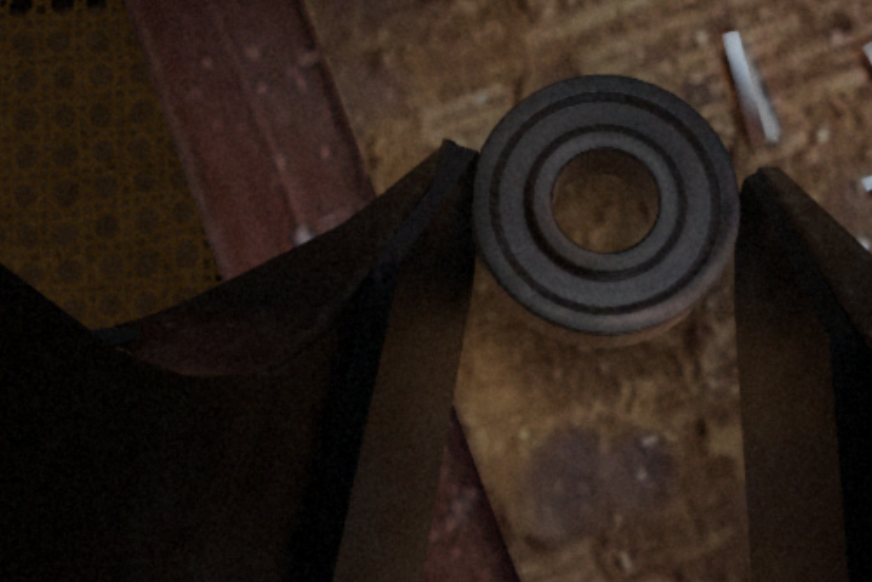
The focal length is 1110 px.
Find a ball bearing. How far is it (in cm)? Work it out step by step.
Location: (516, 168)
Endpoints: (604, 75), (604, 348)
Span in pixels = 348 - 75 = 273 px
Actual span ≈ 3.7 cm
Depth = focal length · actual span / span in pixels = 1110 · 3.7 / 273 = 15.0 cm
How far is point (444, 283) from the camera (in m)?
0.12
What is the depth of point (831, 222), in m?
0.12
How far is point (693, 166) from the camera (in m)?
0.15
